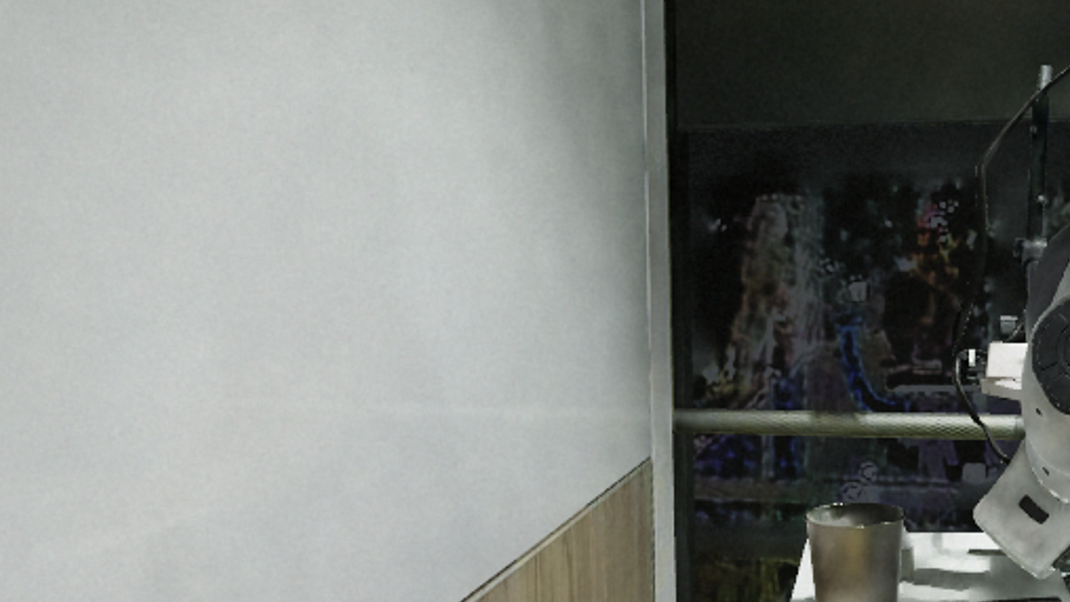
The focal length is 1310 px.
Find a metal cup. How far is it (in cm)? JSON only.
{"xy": [847, 582], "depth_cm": 89.0}
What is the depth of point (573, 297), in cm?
144.8
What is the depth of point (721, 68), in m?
1.880
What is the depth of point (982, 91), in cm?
180.2
